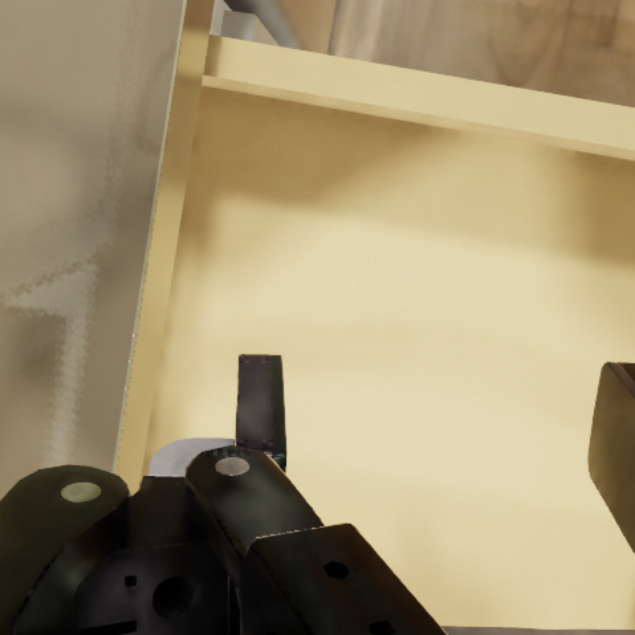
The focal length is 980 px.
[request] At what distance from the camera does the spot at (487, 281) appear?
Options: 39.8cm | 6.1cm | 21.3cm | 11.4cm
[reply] 39.8cm
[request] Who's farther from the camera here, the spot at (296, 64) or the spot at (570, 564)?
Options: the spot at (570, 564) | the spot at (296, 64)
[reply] the spot at (570, 564)
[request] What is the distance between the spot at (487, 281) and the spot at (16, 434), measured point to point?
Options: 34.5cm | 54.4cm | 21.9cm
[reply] 21.9cm
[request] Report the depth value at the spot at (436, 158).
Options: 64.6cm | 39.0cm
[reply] 39.0cm
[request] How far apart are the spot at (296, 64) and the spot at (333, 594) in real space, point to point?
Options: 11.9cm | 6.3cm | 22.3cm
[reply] 22.3cm
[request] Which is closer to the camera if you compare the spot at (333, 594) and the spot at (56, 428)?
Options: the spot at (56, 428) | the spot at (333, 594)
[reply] the spot at (333, 594)
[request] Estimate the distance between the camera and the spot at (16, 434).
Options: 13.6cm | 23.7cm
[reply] 23.7cm
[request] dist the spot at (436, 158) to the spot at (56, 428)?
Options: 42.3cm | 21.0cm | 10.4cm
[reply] 21.0cm
